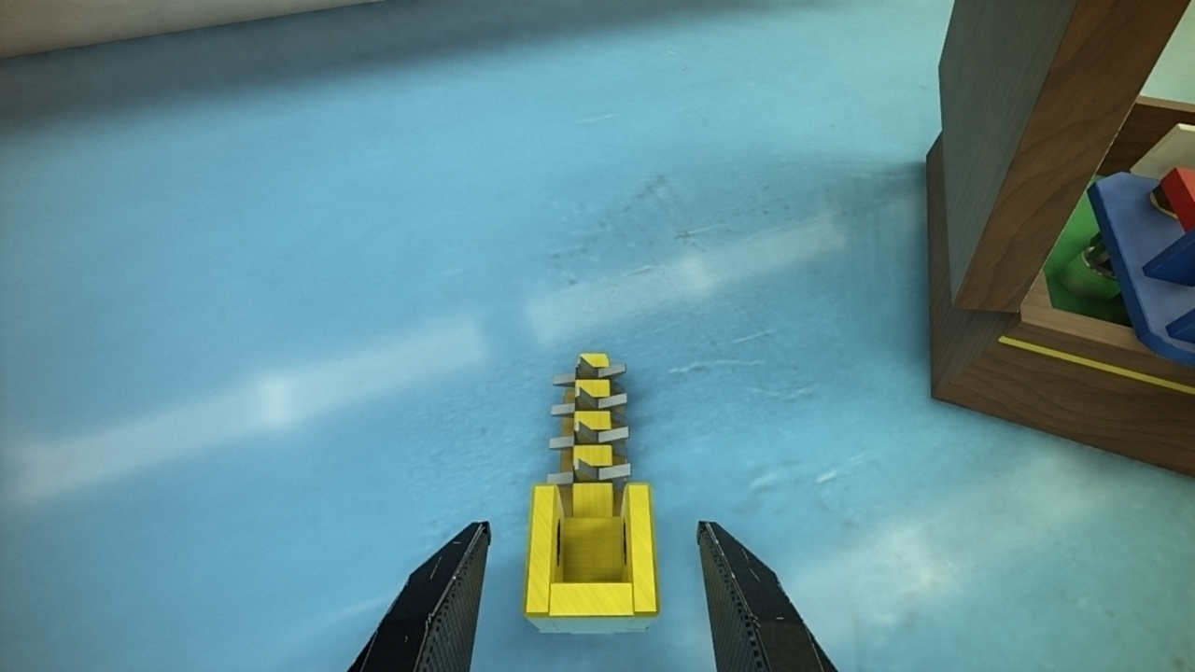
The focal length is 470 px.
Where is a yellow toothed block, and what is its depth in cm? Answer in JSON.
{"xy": [613, 550], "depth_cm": 10.3}
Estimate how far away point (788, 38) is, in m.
0.326
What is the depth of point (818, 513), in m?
0.137
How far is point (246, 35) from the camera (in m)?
0.329
